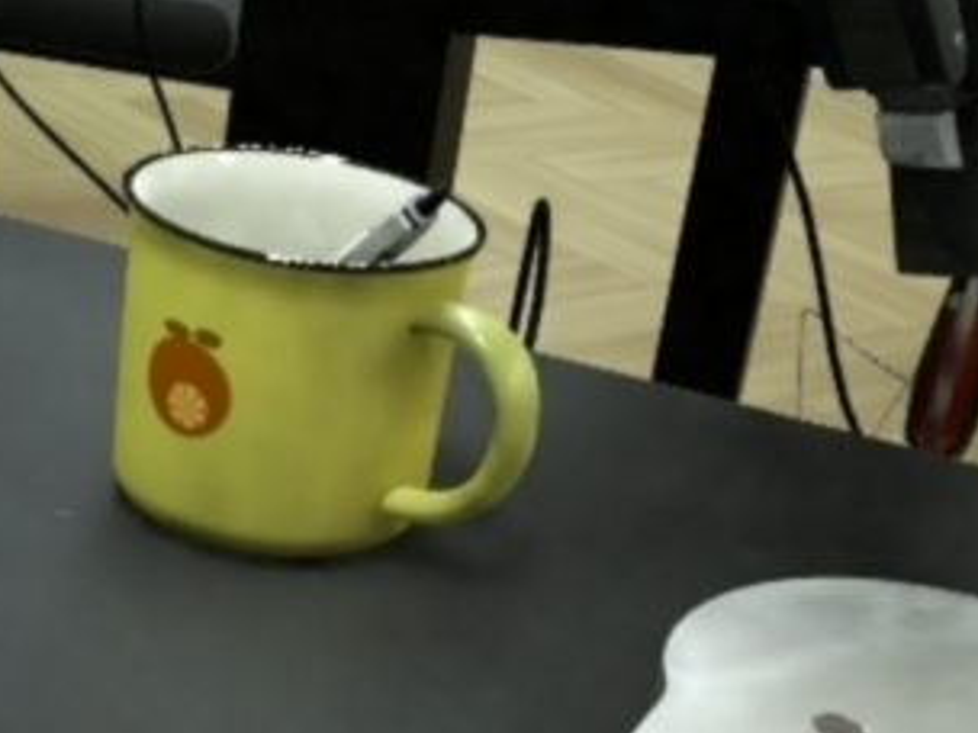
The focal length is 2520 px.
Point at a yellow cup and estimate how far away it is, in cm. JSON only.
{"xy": [291, 380], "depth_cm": 63.7}
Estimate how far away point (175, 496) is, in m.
0.656
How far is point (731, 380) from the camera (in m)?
2.281
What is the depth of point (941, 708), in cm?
61.6
